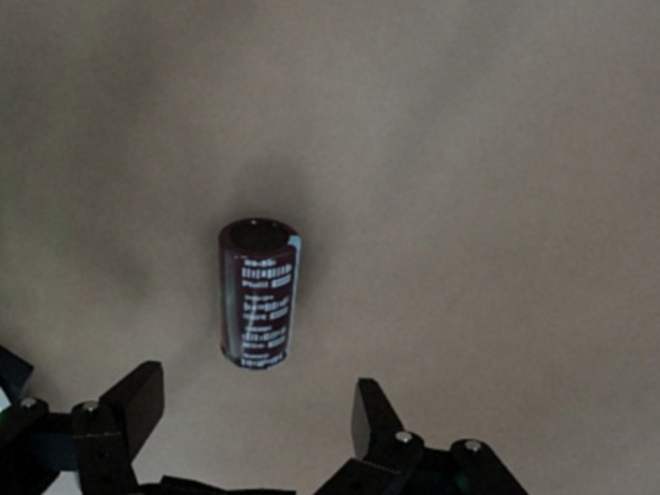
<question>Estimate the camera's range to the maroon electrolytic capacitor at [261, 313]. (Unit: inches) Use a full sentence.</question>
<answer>The distance between the lens and the maroon electrolytic capacitor at [261, 313] is 6.4 inches.</answer>
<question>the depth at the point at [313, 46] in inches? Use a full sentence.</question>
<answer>The point at [313, 46] appears at a camera distance of 5.6 inches.</answer>
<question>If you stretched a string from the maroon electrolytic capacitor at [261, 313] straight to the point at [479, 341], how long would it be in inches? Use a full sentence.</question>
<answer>A straight line from the maroon electrolytic capacitor at [261, 313] to the point at [479, 341] would be 5.2 inches long.</answer>
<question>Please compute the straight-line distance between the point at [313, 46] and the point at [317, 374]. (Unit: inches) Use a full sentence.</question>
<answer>distance from the point at [313, 46] to the point at [317, 374] is roughly 6.7 inches</answer>
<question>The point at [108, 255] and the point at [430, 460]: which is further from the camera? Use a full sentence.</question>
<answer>Of the point at [108, 255] and the point at [430, 460], the more remote from the camera is the point at [108, 255].</answer>
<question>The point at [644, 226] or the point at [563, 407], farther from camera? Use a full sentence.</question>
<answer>Comparing how far the point at [644, 226] and the point at [563, 407] are from the camera, the farther is the point at [563, 407].</answer>
